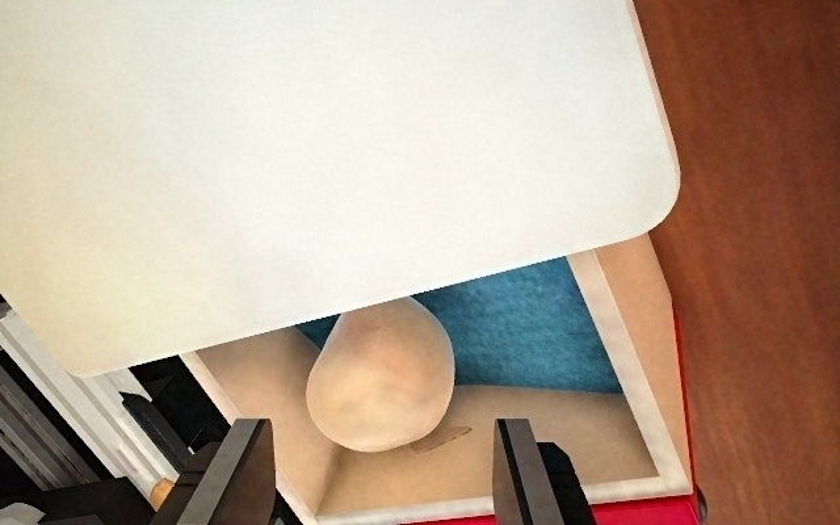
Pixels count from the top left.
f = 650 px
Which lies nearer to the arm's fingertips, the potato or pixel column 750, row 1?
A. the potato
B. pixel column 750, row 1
A.
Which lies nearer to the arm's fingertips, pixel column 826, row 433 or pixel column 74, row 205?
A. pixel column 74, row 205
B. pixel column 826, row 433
A.
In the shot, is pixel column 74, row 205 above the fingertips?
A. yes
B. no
A.
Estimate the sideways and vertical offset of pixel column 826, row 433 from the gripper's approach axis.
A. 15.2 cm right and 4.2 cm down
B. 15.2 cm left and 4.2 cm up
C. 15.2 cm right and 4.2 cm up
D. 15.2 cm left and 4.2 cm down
A.
